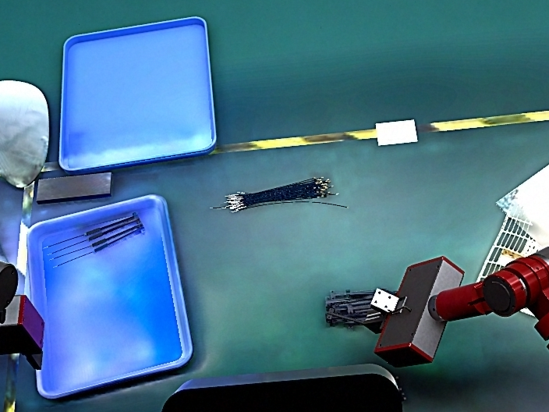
How far into the scene is the blue tray at (129, 80), counting from the camera? Close to 1.78 m.
From this vantage point, how far off is the flat rectangular slab at (72, 192)? The depth is 1.63 m.
Camera-to-spot at pixel (291, 69) range? I'd estimate 1.75 m.
Give the depth of the spot at pixel (467, 367) relative to the camera. I'd say 1.38 m.
Answer this for the image: the spot at pixel (171, 3) closer to the camera than the spot at pixel (443, 183)? No
